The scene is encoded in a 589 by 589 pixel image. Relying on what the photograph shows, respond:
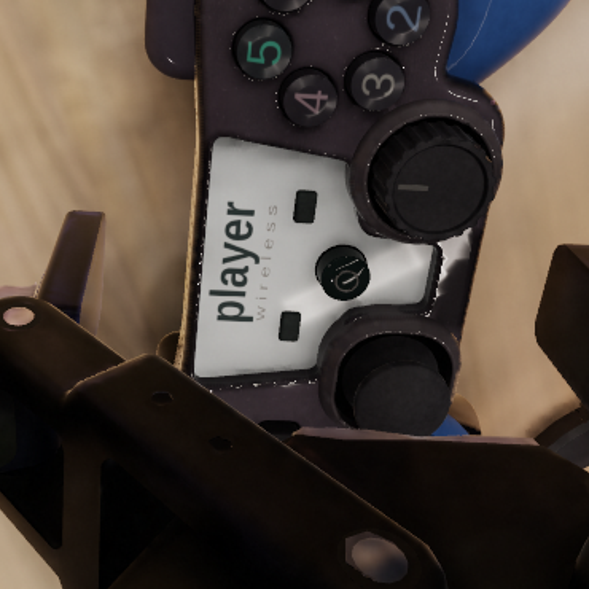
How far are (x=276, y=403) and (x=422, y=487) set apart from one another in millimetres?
81

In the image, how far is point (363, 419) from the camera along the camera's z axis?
0.544 ft

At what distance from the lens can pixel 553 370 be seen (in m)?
0.246

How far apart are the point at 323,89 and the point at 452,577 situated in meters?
0.084

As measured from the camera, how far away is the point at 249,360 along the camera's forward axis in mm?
173

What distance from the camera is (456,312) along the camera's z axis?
0.170 meters

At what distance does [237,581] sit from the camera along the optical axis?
8.0 cm

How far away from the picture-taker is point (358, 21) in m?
0.140

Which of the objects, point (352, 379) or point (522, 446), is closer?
point (522, 446)

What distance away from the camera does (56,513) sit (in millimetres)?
111

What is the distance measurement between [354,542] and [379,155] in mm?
87

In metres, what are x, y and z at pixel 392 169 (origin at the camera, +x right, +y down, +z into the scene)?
(0.017, -0.022, 0.145)

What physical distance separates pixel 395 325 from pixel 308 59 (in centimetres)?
5.5

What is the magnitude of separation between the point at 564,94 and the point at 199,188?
10.2cm

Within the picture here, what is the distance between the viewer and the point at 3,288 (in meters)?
0.124

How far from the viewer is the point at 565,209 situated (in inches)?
8.70

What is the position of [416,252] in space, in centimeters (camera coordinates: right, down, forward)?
(2.4, -0.9, 16.7)

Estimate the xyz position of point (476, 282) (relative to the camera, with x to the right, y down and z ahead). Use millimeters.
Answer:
(47, -4, 226)
